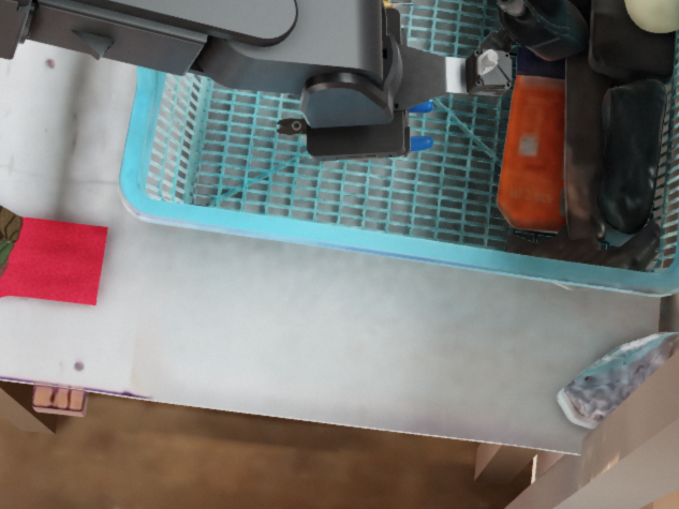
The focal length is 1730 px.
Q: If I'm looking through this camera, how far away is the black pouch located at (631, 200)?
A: Somewhere near 1.24 meters.
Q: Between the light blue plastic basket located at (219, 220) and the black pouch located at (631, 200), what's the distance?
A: The distance is about 0.30 meters.
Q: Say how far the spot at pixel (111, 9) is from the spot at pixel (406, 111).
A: That's roughly 0.24 meters.
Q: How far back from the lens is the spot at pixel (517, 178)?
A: The depth is 1.29 meters.
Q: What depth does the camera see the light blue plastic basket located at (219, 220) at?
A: Close to 1.19 meters.
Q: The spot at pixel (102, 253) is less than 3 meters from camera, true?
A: yep
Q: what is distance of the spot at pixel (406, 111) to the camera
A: It's 1.16 meters away.
